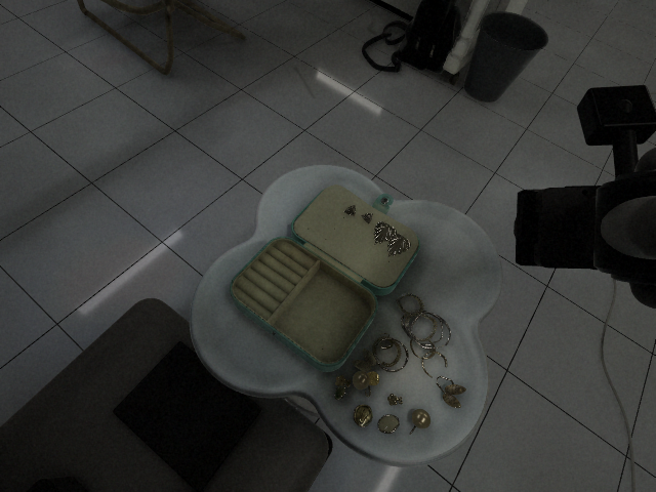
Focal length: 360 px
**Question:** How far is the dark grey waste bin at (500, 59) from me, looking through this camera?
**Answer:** approx. 125.5 cm

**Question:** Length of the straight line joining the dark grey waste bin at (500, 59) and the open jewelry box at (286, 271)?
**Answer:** approx. 124.6 cm

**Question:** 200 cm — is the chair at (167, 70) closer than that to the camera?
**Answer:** yes

